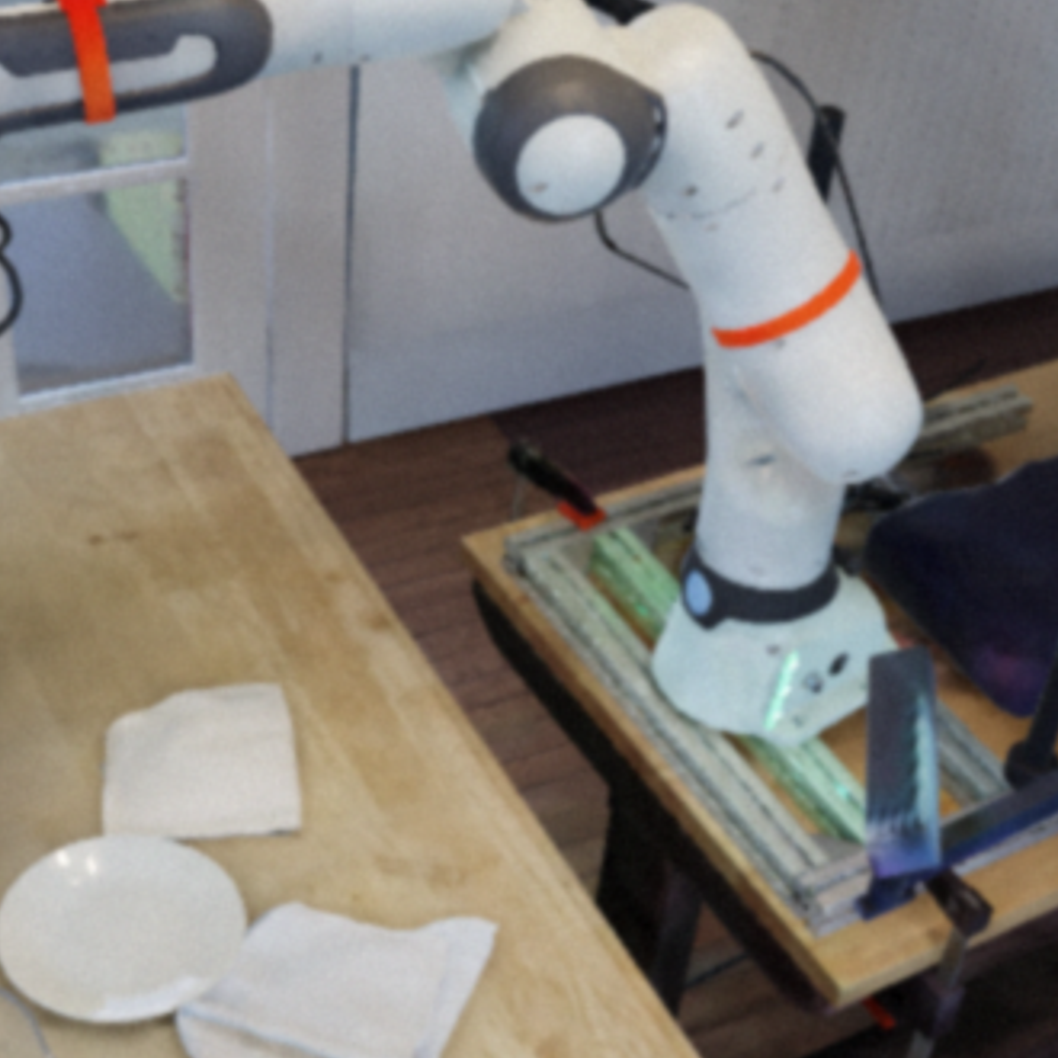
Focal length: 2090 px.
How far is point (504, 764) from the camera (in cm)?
294.2
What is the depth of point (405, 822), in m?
1.605
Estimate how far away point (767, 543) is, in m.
1.628
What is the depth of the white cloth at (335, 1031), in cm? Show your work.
Real size ≈ 18.1 cm
Edges: (180, 1004), (442, 1050)
Size in the image = √((442 - 180)² + (1050 - 1004)²) = 266 px
Distance from the camera = focal length · real size / size in the image = 2090 · 18.1 / 266 = 142.2 cm
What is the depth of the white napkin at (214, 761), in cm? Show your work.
Real size ≈ 14.6 cm
Edges: (100, 766), (294, 758)
Size in the image = √((294 - 100)² + (766 - 758)²) = 194 px
Distance from the camera = focal length · real size / size in the image = 2090 · 14.6 / 194 = 157.3 cm
